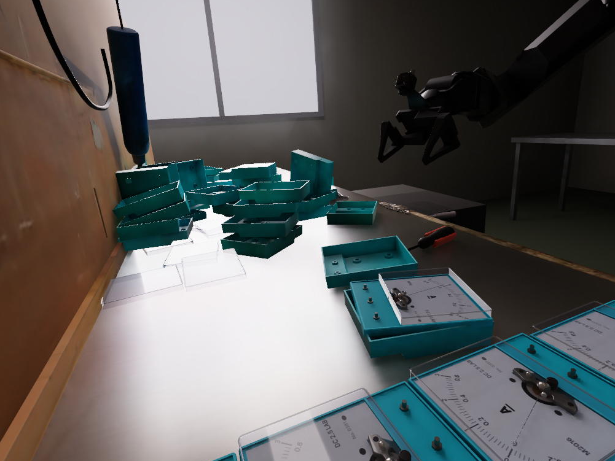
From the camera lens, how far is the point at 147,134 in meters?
0.749

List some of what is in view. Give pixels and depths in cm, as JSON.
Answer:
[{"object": "teal back case", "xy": [290, 188], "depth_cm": 69.1}, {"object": "blue electric screwdriver", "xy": [128, 80], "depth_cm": 66.0}, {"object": "clear plastic cover", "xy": [231, 264], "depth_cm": 50.4}]

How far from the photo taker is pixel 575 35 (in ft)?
2.119

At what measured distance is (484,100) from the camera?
0.715m

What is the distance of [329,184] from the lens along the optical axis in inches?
30.47

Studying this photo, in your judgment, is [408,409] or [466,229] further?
[466,229]

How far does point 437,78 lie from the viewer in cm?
64.0

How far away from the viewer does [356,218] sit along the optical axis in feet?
2.248

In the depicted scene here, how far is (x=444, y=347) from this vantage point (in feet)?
0.962

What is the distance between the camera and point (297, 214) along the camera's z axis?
2.111ft

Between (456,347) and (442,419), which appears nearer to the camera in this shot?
(442,419)

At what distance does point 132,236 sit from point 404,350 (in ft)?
1.635

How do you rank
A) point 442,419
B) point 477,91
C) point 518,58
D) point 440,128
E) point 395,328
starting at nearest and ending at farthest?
point 442,419, point 395,328, point 440,128, point 477,91, point 518,58

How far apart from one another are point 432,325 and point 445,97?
0.485 metres

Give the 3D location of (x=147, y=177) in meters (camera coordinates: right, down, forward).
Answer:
(-0.320, -0.106, 0.697)

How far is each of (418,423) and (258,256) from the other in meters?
0.389

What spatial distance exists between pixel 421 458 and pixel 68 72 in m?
0.466

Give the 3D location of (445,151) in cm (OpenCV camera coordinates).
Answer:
(24.2, -13.8, 57.9)
